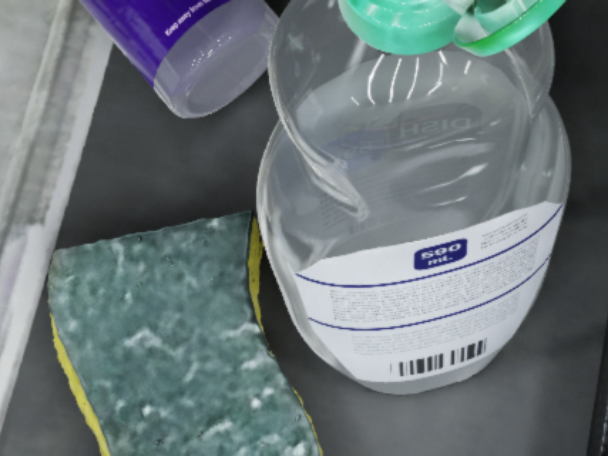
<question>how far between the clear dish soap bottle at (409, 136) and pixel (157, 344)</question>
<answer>Best guess: 183 millimetres.</answer>
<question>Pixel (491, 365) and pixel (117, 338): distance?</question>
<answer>It's about 120 millimetres.</answer>
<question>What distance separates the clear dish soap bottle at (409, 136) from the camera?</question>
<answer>Around 364 millimetres.</answer>
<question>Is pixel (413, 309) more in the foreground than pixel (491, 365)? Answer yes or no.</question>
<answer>yes</answer>
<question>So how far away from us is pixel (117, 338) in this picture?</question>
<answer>That's 526 millimetres.</answer>
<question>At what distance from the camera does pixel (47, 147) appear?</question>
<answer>About 574 millimetres.</answer>
